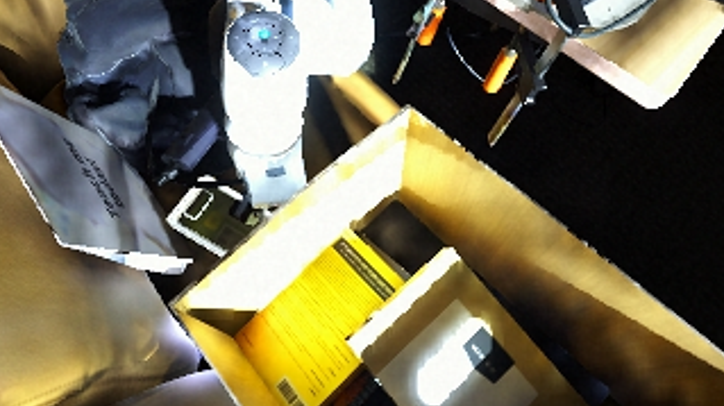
1. Depth to the open brown box at (x=509, y=243), please.
The depth is 22 inches.
2. Which is closer to the camera if you compare the sign at (x=123, y=223) and the spot at pixel (x=459, y=87)?
the sign at (x=123, y=223)
3. does the spot at pixel (x=452, y=388) sit further than 10 inches away from the lens
yes
4. Would you say the spot at pixel (x=718, y=191) lies more than 85 inches from where the camera is?
no
5. The sign at (x=123, y=223) from the open brown box at (x=509, y=243), distance?
Just about 17 inches.
